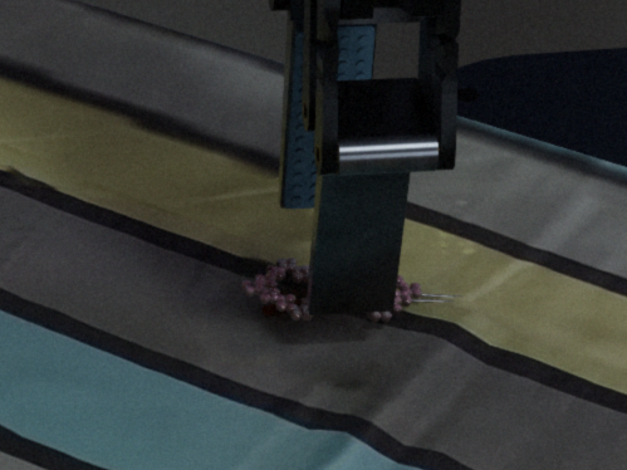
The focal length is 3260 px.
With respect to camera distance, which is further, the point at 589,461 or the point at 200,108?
the point at 200,108

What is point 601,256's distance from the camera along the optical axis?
0.957 meters

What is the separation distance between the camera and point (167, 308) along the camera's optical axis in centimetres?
92.4

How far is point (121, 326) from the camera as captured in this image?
0.917 m

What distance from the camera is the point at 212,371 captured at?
900 millimetres

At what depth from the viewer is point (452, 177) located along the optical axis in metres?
0.990

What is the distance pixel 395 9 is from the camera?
0.837m

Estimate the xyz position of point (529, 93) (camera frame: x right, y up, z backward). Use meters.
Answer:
(0.100, 0.065, -1.508)

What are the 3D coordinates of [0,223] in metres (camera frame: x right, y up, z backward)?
(-0.092, 0.004, -0.956)

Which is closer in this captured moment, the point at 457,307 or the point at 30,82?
the point at 457,307

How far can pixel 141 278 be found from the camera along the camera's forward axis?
93.7 centimetres

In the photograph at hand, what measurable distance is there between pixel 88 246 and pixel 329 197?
0.109 metres

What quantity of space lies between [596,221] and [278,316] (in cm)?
11.0

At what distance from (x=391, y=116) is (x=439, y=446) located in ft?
0.309

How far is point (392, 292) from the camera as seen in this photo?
0.891 metres

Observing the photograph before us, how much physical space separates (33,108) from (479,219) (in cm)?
14.7

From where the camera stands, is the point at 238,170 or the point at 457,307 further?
the point at 238,170
